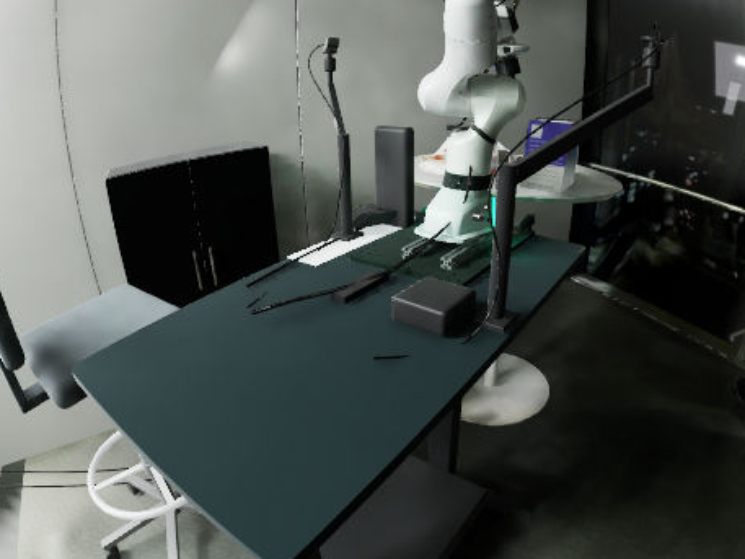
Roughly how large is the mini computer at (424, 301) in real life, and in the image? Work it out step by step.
Real size ≈ 13.1 cm
Edges: (398, 293), (469, 316)
Apparent size = sqrt((469 - 398)^2 + (316 - 293)^2) = 75 px
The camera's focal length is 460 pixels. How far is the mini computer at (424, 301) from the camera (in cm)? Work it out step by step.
Distance from the camera = focal length * real size / apparent size = 460 * 13.1 / 75 = 80.3 cm
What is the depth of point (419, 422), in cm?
58.7
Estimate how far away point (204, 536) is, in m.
1.445
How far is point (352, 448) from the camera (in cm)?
54.4
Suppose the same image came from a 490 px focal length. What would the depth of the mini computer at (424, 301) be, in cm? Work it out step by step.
Distance from the camera = focal length * real size / apparent size = 490 * 13.1 / 75 = 85.6 cm
